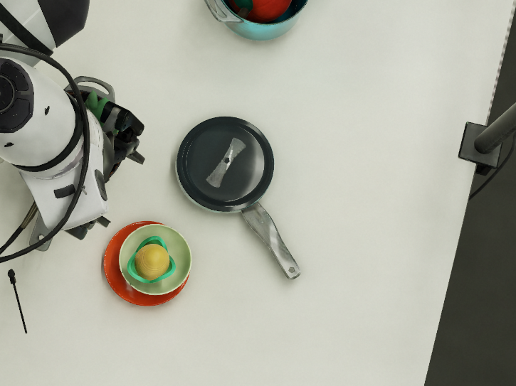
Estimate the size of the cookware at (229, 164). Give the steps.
Real span ≈ 11.3 cm
Opposite edges: (176, 164), (274, 164)
Span in pixels = 274 - 176 = 98 px
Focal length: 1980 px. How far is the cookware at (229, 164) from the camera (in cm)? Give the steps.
Distance from the camera = focal length × real span / span in pixels = 1980 × 11.3 / 98 = 228.3 cm
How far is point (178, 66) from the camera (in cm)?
234.3
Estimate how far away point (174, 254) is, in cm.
227.0
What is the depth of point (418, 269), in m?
2.319
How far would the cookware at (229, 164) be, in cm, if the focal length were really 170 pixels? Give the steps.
Distance from the camera = focal length × real span / span in pixels = 170 × 11.3 / 98 = 19.6 cm
